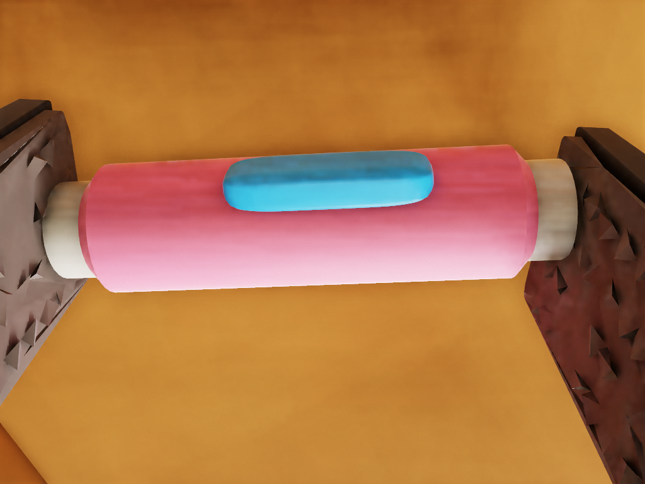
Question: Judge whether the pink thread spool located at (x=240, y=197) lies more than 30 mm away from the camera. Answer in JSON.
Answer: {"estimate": true}

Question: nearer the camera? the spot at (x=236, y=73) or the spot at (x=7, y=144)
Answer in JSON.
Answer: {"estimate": "spot at (x=7, y=144)"}

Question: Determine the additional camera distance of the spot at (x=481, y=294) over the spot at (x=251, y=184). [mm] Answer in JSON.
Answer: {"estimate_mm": 39}

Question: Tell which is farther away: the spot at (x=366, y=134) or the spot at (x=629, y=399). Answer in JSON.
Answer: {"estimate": "spot at (x=366, y=134)"}

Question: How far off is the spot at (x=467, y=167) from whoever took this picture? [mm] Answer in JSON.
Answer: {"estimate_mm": 67}

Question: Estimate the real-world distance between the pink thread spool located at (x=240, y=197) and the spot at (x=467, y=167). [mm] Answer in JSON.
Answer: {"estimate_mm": 26}

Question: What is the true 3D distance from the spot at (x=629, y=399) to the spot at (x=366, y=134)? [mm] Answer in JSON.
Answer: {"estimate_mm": 52}

